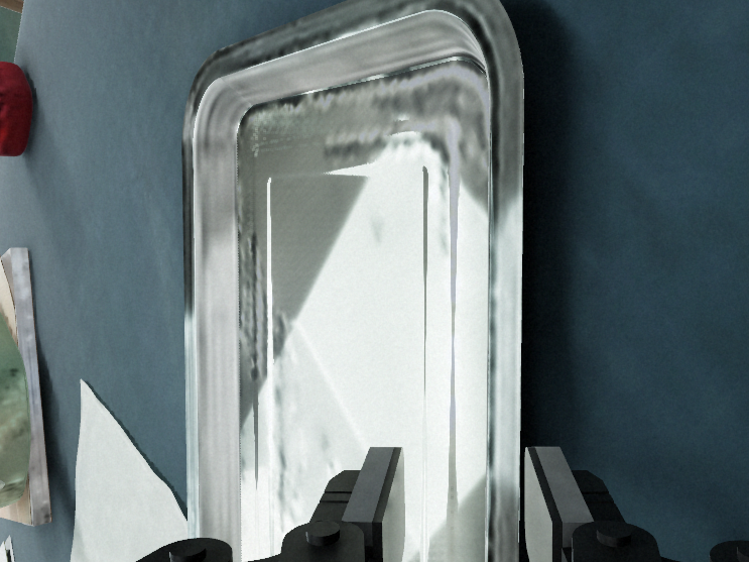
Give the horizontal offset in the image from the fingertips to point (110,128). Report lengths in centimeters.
Left 20.1 cm.
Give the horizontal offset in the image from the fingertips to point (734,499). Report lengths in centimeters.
Right 5.5 cm.
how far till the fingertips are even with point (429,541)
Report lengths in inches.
2.6 in.
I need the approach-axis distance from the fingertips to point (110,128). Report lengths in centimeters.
27.8 cm.
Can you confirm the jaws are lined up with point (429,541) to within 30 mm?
No.
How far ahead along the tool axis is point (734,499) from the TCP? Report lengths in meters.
0.006 m.
